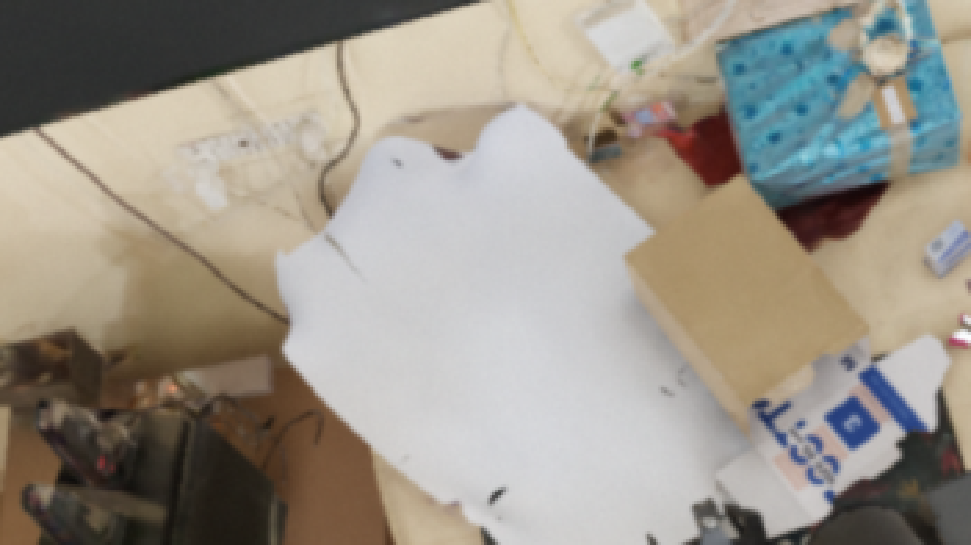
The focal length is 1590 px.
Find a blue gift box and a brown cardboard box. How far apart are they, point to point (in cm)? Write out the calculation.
Blue gift box: pixel (792, 148), depth ≈ 207.0 cm
Brown cardboard box: pixel (726, 255), depth ≈ 204.1 cm
Difference across the image ≈ 17.0 cm
Depth difference = 207.0 - 204.1 = 2.9 cm
Straight-line distance = sqrt(difference across the image^2 + depth difference^2) = sqrt(17.0^2 + 2.9^2) = 17.2 cm
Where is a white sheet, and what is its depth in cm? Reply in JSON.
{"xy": [471, 325], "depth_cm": 217.8}
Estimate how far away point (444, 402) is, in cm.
214.3
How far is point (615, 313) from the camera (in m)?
2.173
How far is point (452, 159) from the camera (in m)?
2.108
